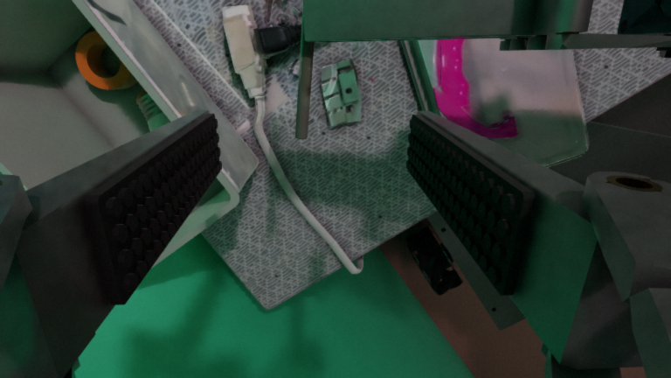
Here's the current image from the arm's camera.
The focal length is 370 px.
- planar fingertip move to the white cord at (286,187): 2.4 cm to the left, 7.9 cm down
- planar fingertip move to the white extension socket at (244,62): 4.9 cm to the left, 1.9 cm up
- planar fingertip move to the spot at (248,28): 4.4 cm to the left, 4.1 cm up
- planar fingertip move to the spot at (47,144): 18.0 cm to the left, 3.2 cm down
- planar fingertip move to the spot at (291,42): 1.5 cm to the left, 3.2 cm up
